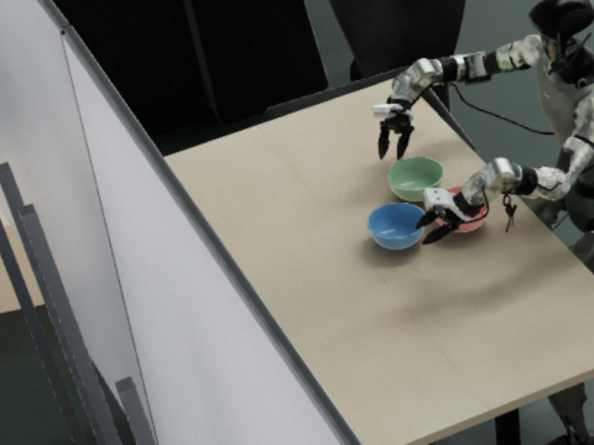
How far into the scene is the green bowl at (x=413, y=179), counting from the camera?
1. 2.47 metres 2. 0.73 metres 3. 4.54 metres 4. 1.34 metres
3
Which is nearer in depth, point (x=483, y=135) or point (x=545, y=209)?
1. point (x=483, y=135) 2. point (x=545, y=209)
2
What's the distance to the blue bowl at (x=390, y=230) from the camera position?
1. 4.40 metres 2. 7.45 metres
1
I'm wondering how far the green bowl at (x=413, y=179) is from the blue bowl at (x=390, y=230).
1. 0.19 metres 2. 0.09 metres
1
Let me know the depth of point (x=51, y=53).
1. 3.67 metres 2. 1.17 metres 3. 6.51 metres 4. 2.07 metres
1
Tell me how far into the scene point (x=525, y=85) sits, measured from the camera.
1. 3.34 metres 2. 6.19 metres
2
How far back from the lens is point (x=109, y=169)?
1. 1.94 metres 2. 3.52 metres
2
